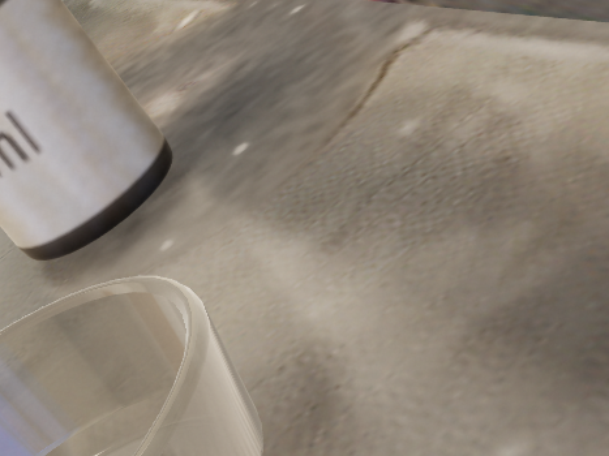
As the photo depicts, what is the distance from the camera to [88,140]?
0.758ft

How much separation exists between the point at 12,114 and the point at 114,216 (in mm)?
21

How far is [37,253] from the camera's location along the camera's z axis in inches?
9.42

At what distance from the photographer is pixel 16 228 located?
237 millimetres

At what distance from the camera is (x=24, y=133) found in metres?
0.23

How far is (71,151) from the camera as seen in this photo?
0.755 feet

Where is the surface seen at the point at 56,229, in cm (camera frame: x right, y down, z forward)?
(-3.7, 0.0, 23.4)

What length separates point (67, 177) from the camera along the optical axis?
0.757 ft

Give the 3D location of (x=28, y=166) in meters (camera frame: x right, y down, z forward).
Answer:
(-0.041, -0.009, 0.230)

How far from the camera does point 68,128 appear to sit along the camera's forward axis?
0.23 meters

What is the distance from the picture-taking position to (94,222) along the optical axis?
0.23 m

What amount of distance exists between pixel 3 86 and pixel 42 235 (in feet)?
0.08

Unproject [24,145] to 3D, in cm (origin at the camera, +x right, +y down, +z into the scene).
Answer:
(-4.1, -1.2, 22.8)

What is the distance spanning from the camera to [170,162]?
0.796 ft
